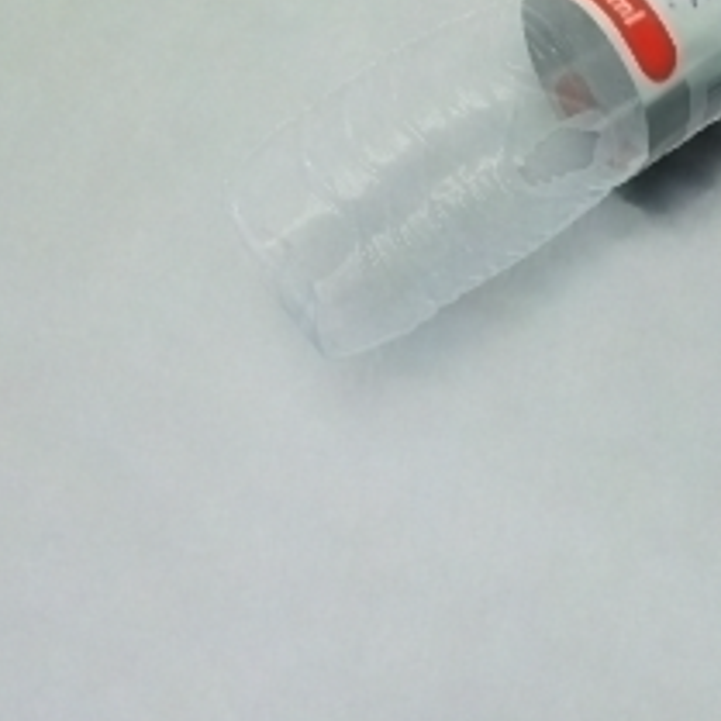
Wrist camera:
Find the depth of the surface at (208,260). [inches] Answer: That's 9.7 inches.
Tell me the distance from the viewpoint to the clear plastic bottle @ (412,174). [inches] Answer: The clear plastic bottle @ (412,174) sits about 6.4 inches away.
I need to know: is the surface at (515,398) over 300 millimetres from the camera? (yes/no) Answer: no
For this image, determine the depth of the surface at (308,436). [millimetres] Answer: The depth is 223 millimetres.
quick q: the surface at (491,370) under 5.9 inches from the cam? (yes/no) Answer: no
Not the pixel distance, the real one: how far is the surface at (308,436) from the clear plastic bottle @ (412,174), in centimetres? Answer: Around 9.6 centimetres, point to point.
